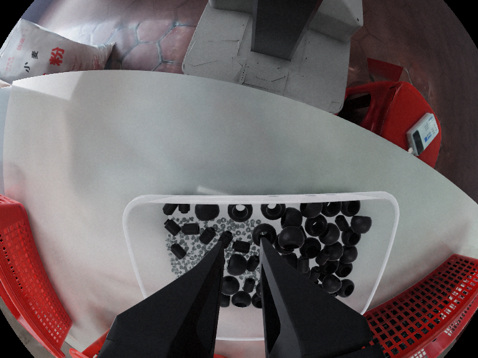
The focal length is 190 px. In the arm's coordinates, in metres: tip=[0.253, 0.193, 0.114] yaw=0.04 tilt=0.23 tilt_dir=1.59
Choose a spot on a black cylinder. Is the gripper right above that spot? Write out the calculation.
Black cylinder: at (244, 246)
Where the gripper would land: (242, 225)
Offset right in the picture ≈ 0.002 m
Offset up in the picture ≈ -0.012 m
Picture right, in the arm's axes = (cos(yaw), sin(yaw)) = (cos(0.04), sin(0.04)) = (0.999, 0.040)
Picture up, in the arm's axes = (-sin(yaw), cos(yaw)) = (-0.040, 0.999)
Move = offset right × picture right + offset up × picture up = 0.002 × (0.999, 0.040) + (-0.012) × (-0.040, 0.999) = (0.002, -0.012) m
Target = tip + move = (0.253, 0.193) + (0.002, -0.012) = (0.255, 0.181) m
Distance to move = √(0.002² + (-0.012)²) = 0.012 m
Lined up (within 0.02 m)? 0.012 < 0.02, so yes
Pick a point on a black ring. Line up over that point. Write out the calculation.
Black ring: at (233, 215)
Where the gripper would land: (242, 225)
Offset right in the picture ≈ -0.007 m
Offset up in the picture ≈ 0.012 m
Picture right, in the arm's axes = (cos(yaw), sin(yaw)) = (cos(0.04), sin(0.04)) = (0.999, 0.040)
Picture up, in the arm's axes = (-sin(yaw), cos(yaw)) = (-0.040, 0.999)
Move = offset right × picture right + offset up × picture up = -0.007 × (0.999, 0.040) + 0.012 × (-0.040, 0.999) = (-0.007, 0.012) m
Target = tip + move = (0.253, 0.193) + (-0.007, 0.012) = (0.246, 0.205) m
Distance to move = √((-0.007)² + 0.012²) = 0.014 m
Lined up before moving (within 0.02 m)? 0.014 < 0.02, so yes
